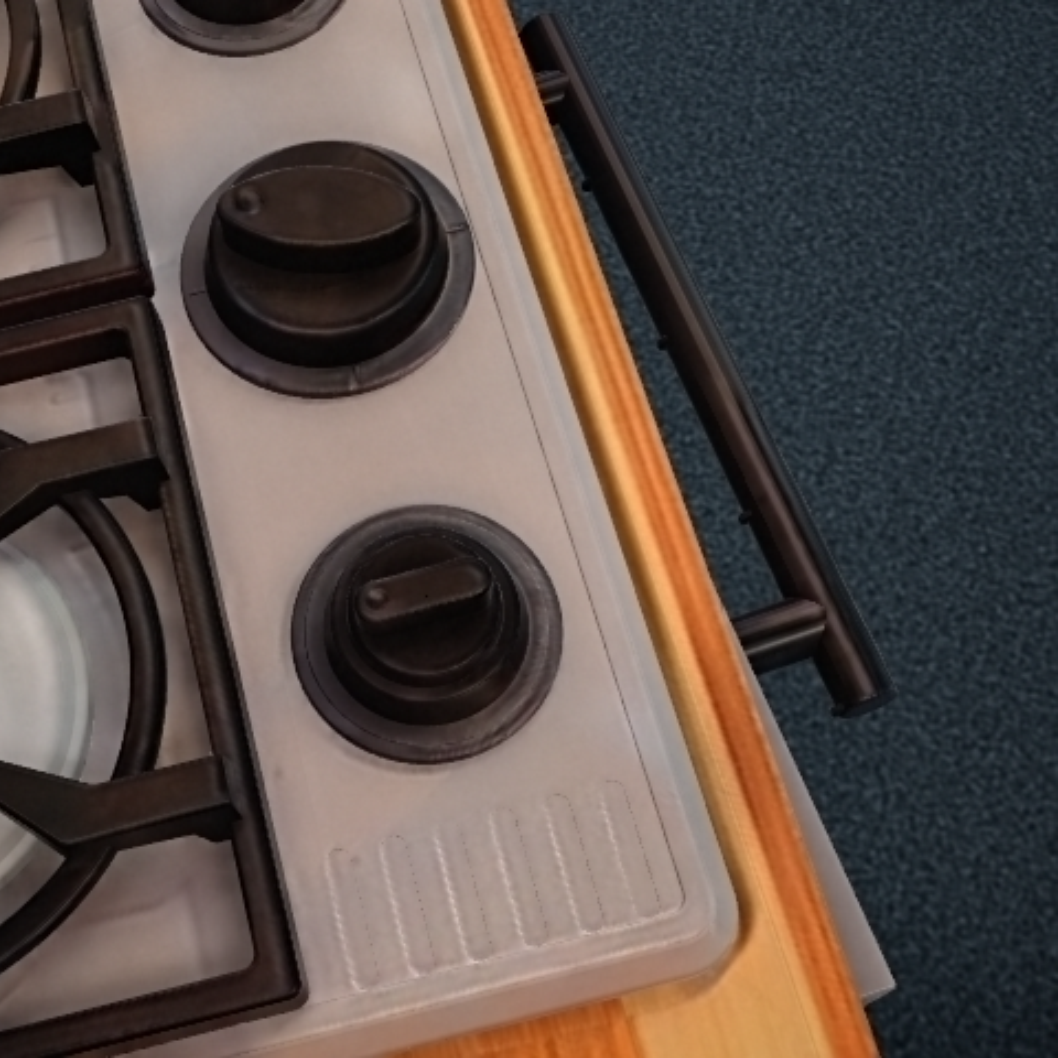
- Can I get the width of the knob at (360, 245)? Report lengths in cm. Format: JSON
- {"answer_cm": 4.9}
- When you look at this photo, can you tell me which of the two, the oven door or the knob at (360, 245), is positioned farther away from the camera that took it? Format: JSON
- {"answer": "oven door"}
